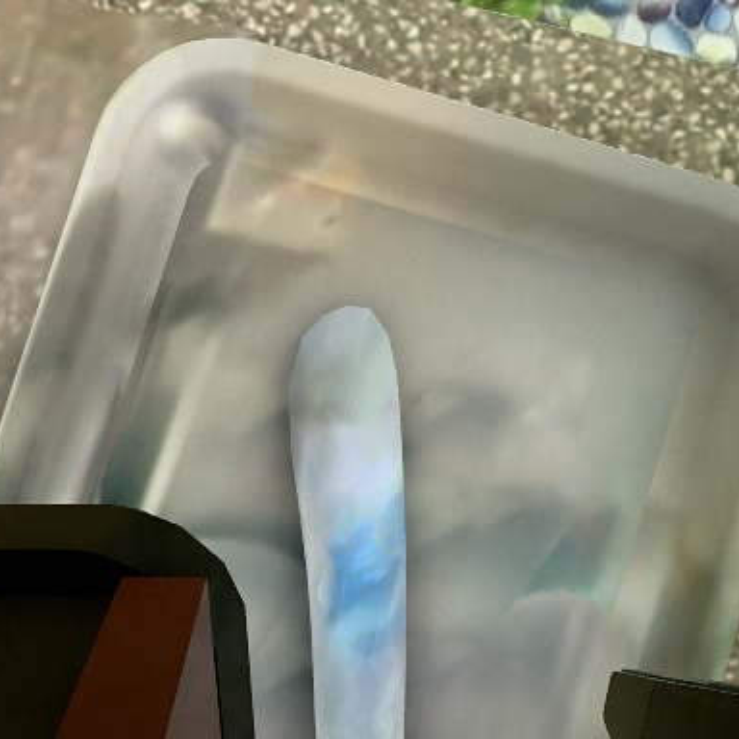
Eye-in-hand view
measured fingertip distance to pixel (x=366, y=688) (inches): 2.9
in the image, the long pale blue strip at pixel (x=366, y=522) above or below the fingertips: above
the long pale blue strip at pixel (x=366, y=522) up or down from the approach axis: down
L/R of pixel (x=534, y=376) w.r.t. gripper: right
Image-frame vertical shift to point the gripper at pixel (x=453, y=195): up
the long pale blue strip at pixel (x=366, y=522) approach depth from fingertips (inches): 2.6
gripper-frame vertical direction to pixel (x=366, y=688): down
